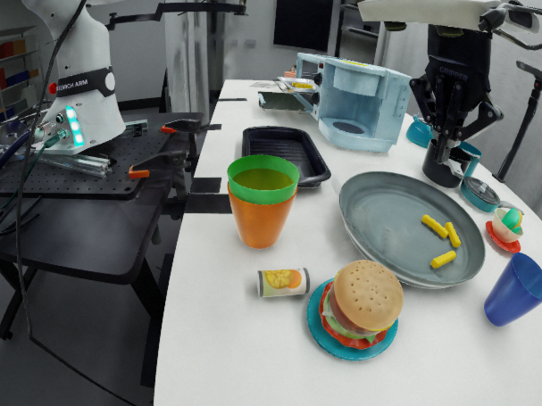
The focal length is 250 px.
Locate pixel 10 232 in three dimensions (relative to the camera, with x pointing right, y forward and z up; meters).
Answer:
(-0.392, 0.220, -0.046)

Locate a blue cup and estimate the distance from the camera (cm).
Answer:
(523, 294), 15.6 cm

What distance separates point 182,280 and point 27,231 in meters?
0.282

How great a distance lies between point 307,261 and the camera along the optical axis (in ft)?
0.951

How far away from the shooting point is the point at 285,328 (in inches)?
8.59

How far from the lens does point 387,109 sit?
502mm

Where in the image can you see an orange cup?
(266,223)

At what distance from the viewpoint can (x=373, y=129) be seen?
559mm

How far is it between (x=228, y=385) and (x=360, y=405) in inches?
4.60

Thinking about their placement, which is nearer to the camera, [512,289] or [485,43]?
[485,43]

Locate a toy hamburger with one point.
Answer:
(370, 310)

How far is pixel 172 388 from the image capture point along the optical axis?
0.157 meters

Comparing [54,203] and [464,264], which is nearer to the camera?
[464,264]

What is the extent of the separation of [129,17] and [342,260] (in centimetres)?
83.8

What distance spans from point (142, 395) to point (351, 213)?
940 millimetres

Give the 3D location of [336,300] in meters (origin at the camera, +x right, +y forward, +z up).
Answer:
(0.055, 0.192, -0.082)

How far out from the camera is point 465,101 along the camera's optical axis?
7.38 inches

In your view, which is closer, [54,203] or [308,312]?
[308,312]

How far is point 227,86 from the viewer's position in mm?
1143

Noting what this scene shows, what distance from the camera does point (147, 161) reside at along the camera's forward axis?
365 mm

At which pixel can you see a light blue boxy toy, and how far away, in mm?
[343, 117], 641 mm
